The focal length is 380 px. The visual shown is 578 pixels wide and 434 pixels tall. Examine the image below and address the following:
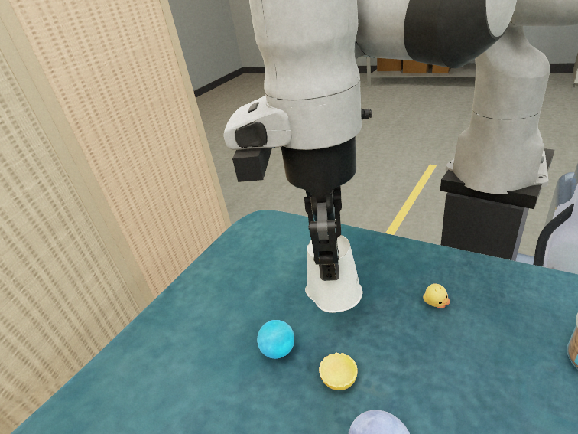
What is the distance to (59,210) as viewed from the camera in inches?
37.76

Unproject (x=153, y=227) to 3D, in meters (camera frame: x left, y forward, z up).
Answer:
(0.456, 1.273, -0.036)

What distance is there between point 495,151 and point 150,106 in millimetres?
970

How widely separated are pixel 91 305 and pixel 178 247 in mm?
385

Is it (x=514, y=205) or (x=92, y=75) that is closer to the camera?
(x=514, y=205)

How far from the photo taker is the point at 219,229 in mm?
1586

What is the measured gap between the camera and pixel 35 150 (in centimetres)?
89.2

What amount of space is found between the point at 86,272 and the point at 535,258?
108.3 cm

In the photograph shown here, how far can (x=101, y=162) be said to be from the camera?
106.8cm

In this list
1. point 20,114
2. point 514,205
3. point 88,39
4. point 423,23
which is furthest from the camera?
point 88,39

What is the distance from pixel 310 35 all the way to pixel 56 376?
3.468 ft

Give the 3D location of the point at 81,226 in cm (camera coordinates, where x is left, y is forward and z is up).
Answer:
(56.3, 102.7, -2.5)

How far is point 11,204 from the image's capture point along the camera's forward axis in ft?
2.75

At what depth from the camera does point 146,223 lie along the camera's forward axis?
1.25 m

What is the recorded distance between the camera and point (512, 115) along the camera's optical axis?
25.57 inches

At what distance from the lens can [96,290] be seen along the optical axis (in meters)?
1.08

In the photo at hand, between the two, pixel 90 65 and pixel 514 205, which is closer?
pixel 514 205
